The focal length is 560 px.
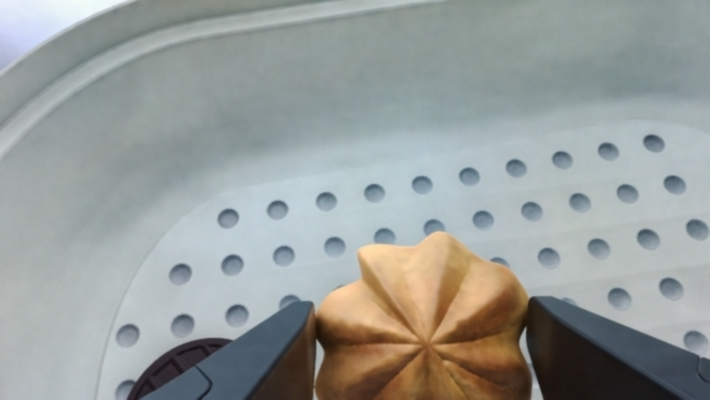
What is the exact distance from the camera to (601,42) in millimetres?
192

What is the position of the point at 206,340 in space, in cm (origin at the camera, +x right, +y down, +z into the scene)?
(-4.1, 3.9, 15.7)

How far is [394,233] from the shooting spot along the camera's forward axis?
0.176 metres

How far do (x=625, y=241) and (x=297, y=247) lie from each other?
10.1 centimetres

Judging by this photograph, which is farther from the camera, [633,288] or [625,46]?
[625,46]

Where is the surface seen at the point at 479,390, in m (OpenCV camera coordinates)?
(0.021, 0.033, 0.097)

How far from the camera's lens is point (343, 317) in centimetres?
10.4

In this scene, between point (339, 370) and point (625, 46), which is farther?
point (625, 46)

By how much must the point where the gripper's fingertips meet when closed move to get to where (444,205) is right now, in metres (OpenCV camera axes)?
(0.017, -0.023, 0.071)

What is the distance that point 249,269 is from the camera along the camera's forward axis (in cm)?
17.2

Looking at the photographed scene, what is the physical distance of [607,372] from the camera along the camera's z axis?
0.252 feet

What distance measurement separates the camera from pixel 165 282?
0.171 metres

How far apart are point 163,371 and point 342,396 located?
7.3 centimetres

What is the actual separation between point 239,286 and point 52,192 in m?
0.061

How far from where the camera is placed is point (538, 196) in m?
0.181

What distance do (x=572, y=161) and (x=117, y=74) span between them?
14.5 centimetres

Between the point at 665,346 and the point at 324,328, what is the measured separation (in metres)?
0.056

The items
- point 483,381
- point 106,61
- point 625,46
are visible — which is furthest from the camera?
point 625,46

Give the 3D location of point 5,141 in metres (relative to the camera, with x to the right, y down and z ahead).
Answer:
(-0.094, -0.016, 0.151)

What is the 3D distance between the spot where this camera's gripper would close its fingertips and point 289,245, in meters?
0.074

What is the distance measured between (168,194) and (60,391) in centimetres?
6.6

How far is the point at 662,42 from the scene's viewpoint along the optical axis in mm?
193

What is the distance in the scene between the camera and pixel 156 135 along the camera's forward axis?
7.17 inches

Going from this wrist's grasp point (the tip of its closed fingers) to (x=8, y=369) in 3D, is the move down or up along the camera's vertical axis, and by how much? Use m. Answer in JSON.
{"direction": "down", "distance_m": 0.022}

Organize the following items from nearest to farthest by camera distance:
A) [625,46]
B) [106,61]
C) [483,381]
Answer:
[483,381]
[106,61]
[625,46]

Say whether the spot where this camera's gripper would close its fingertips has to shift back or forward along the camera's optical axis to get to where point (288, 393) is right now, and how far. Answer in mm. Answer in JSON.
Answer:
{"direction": "back", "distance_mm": 27}
